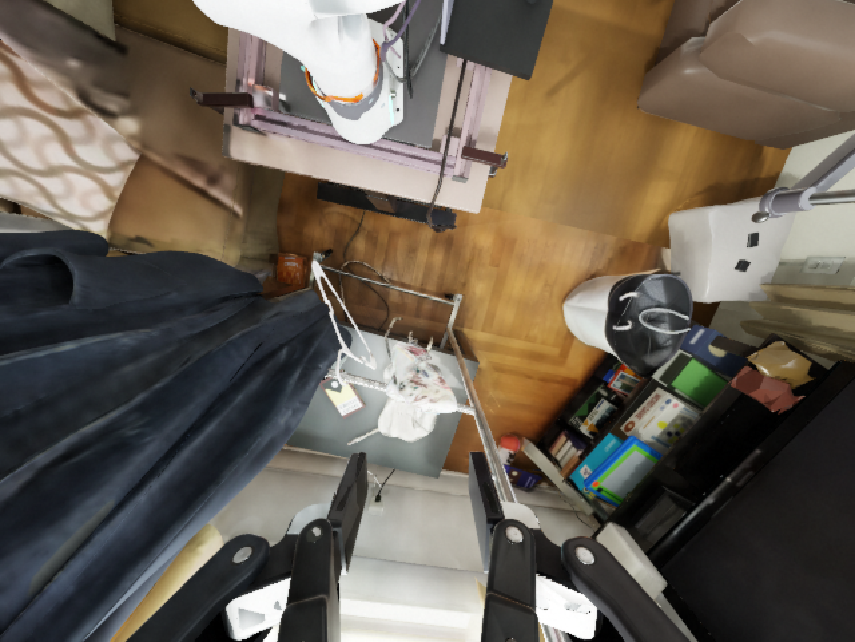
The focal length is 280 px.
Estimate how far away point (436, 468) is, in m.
1.204
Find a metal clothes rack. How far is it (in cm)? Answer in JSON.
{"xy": [492, 451], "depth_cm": 53.4}
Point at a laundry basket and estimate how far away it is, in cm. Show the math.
Location: (597, 316)
Edges: (605, 351), (653, 274)
Apparent span = √((653 - 605)² + (351 - 274)²) = 91 px
True span ≈ 40.9 cm
Distance = focal length × true span / apparent span = 280 × 40.9 / 91 = 125.8 cm
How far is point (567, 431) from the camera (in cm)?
163.0
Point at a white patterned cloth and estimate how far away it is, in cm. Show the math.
Location: (406, 379)
Edges: (392, 349), (432, 413)
Apparent span = √((432 - 392)² + (413 - 349)²) = 75 px
True span ≈ 19.7 cm
Distance = focal length × true span / apparent span = 280 × 19.7 / 75 = 73.5 cm
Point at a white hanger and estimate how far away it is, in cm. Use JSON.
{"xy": [315, 269], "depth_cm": 69.1}
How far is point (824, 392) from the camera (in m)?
0.936
